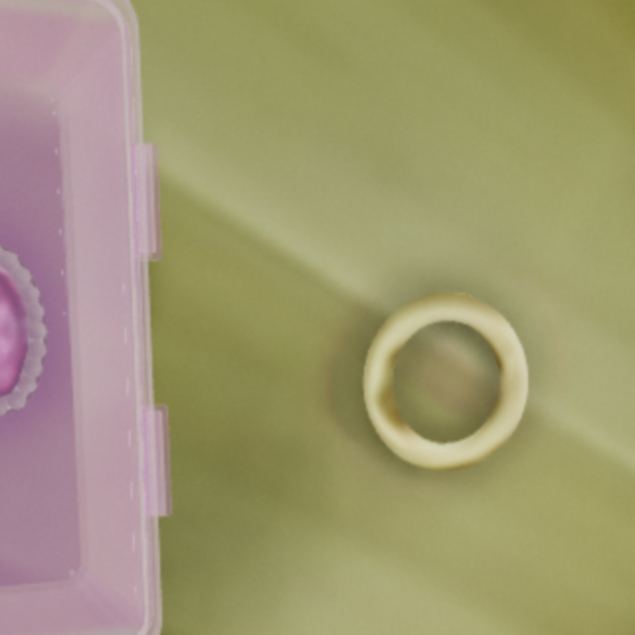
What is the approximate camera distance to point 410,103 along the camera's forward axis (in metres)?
0.25

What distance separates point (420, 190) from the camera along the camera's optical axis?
9.94 inches

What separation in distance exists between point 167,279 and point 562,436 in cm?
9.9

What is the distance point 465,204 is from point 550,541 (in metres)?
0.08

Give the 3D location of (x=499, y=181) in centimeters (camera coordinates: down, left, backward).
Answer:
(-3.0, -4.1, -25.9)

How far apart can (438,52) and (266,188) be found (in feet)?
0.17

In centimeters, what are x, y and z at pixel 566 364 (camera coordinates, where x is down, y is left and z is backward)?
(1.1, -5.9, -26.4)

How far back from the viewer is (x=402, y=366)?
0.25m

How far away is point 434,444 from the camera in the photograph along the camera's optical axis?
9.67 inches

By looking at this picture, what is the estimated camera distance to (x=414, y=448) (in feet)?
0.80

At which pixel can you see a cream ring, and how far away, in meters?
(473, 453), 0.247 meters

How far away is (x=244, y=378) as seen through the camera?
0.24 m

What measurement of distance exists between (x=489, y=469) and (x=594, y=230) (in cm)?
6.2

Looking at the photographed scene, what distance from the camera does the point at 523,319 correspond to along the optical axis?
0.855ft

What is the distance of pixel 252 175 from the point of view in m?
0.24
